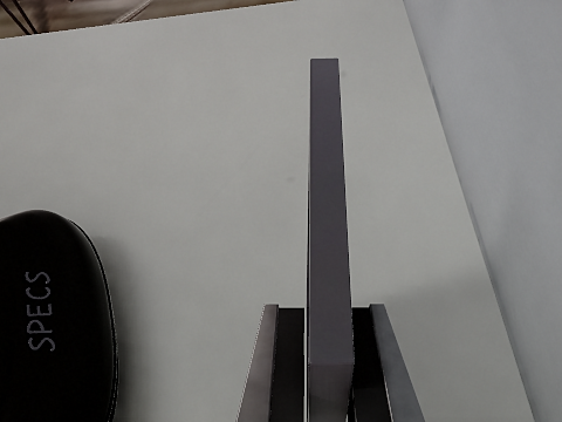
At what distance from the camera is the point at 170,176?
42.3cm

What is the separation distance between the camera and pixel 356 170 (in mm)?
403

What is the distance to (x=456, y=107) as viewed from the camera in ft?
1.23

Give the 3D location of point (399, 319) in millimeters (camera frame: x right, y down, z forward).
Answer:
(69, 63, 330)

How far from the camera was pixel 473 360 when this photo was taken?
31.0cm

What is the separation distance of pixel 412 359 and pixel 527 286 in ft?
0.25

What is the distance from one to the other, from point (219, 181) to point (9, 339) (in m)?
0.17

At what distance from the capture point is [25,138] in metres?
0.47

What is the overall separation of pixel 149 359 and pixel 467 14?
0.27 meters

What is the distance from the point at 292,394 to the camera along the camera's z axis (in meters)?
0.14

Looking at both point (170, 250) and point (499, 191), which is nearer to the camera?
point (499, 191)

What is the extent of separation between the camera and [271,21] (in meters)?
0.53

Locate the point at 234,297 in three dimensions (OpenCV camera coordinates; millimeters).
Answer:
(-28, 53, 354)

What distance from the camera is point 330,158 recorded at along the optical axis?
0.549 feet

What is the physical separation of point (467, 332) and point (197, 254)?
0.17 meters

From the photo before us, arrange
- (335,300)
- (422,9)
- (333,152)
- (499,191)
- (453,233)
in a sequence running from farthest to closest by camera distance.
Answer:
(422,9), (453,233), (499,191), (333,152), (335,300)
